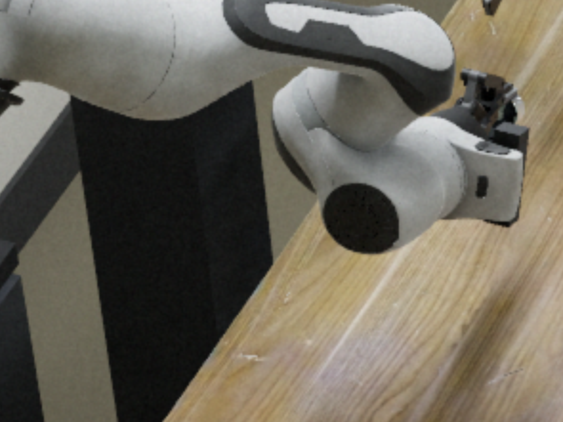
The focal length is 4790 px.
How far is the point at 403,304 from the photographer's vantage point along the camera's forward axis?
14.888 ft

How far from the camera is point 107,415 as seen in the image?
18.867ft

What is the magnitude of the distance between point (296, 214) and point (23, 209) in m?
0.34

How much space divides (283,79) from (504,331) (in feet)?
5.76

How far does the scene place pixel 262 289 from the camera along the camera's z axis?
457.2 cm

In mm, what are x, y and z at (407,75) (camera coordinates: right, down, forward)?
(110, -118, 4179)

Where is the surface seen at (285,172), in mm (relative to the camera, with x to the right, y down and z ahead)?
(5, -48, 6070)

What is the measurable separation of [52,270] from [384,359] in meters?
1.53

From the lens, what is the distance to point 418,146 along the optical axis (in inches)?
168.57

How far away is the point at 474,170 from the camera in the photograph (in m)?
4.31

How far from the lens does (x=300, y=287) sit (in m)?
4.57

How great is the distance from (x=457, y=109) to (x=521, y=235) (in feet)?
0.83

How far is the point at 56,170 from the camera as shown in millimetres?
6042

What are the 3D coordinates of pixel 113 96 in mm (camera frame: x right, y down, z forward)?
(-142, -97, 4049)

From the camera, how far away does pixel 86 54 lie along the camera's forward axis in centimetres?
400.4

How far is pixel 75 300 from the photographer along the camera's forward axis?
5.92 m

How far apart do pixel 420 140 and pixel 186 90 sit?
299 millimetres
